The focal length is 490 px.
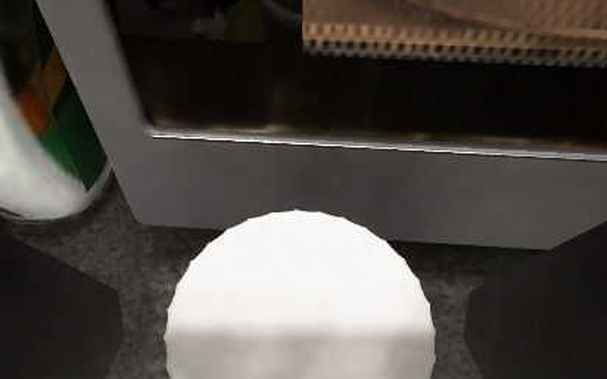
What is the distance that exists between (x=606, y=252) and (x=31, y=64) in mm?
183

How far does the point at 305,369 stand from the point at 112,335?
0.038 metres

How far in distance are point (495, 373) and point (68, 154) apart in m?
0.184

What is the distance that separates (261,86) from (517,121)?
7.8cm

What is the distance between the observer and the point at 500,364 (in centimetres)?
8.6

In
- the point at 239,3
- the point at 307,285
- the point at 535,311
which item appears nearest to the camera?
the point at 535,311

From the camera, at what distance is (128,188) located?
0.608ft

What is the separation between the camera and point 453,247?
23.0cm

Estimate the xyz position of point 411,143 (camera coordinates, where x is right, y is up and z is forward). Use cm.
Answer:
(3.5, 1.5, 15.9)

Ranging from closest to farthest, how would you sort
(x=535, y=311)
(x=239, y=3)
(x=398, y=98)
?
(x=535, y=311), (x=239, y=3), (x=398, y=98)

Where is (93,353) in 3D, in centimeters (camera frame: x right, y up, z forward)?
(-3.7, -2.9, 8.7)

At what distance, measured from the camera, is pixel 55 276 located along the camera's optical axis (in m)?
0.073

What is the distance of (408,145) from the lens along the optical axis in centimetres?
15.8

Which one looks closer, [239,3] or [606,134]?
[239,3]

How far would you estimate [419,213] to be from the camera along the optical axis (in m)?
0.185

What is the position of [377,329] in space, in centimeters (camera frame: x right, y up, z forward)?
(1.4, -2.6, 9.3)

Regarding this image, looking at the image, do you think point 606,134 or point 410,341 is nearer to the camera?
point 410,341

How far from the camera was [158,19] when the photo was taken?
0.129 metres

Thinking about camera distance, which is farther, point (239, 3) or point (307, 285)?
point (239, 3)

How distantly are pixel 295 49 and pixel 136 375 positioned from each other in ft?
0.462

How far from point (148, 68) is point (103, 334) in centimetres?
8.1

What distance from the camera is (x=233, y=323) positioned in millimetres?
92

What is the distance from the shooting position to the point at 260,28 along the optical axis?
130mm
